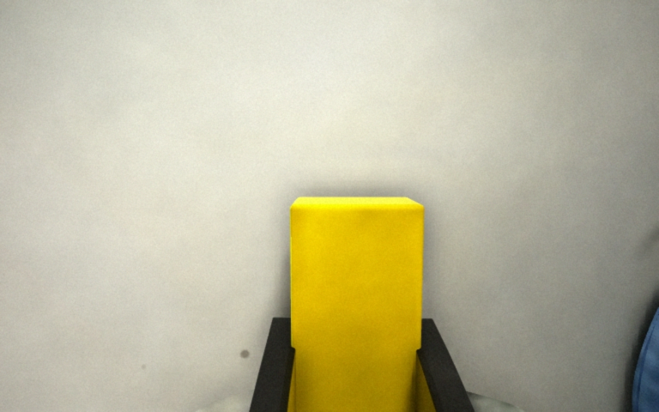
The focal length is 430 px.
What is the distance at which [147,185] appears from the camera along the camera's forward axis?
0.12 meters

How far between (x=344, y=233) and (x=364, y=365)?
0.03m

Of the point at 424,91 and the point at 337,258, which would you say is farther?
the point at 424,91

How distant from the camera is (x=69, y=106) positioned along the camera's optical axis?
0.12 metres

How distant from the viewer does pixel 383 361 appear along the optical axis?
92 millimetres

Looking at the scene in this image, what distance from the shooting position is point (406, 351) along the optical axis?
92 millimetres

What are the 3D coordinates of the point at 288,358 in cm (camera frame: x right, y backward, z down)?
(-0.8, -8.8, 3.1)

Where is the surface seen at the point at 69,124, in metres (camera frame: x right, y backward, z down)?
(-0.069, -0.116, -0.022)

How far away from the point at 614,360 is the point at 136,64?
156 millimetres

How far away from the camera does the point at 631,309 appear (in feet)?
0.40

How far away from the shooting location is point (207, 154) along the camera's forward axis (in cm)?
11.7

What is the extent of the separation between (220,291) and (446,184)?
0.228ft

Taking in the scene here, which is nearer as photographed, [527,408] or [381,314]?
[381,314]

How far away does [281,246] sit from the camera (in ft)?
0.39

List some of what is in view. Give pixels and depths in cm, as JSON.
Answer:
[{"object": "yellow block", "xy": [338, 348], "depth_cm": 9.2}]

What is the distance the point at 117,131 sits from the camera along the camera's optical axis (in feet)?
0.38

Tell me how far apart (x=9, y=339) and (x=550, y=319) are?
0.506 feet
